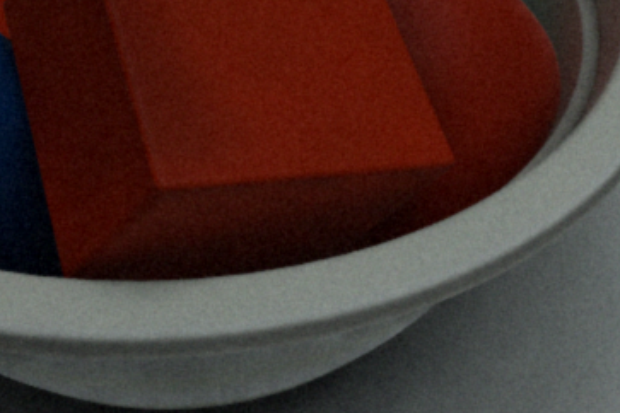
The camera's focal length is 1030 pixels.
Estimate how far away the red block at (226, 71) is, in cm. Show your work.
Physical span ≈ 4.5 cm
Opposite edges: (27, 116), (399, 34)
Apparent span = √((399 - 27)² + (116 - 34)²) = 381 px
Distance = focal length × physical span / apparent span = 1030 × 4.5 / 381 = 12.2 cm
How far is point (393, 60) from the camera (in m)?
0.125
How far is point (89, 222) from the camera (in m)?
0.109
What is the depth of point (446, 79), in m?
0.138
